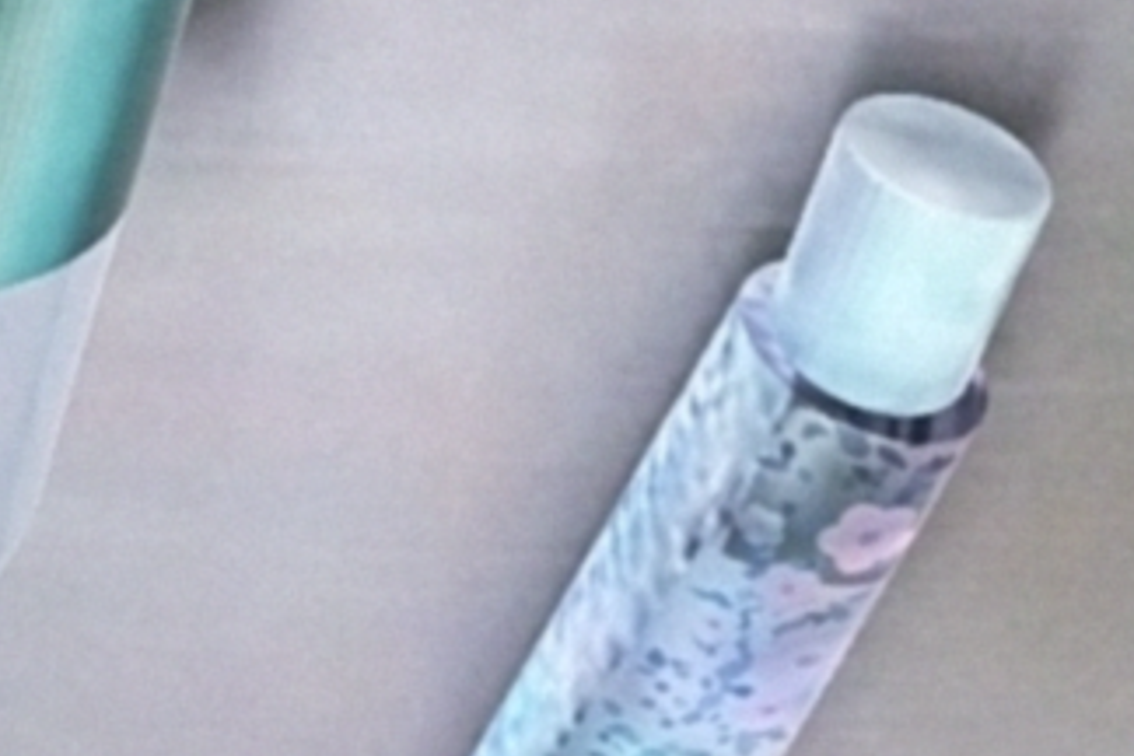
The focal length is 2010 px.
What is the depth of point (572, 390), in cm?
27.7
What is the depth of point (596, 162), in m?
0.260
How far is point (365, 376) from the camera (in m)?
0.275
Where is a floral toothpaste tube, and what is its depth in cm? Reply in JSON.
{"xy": [754, 631], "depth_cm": 26.0}
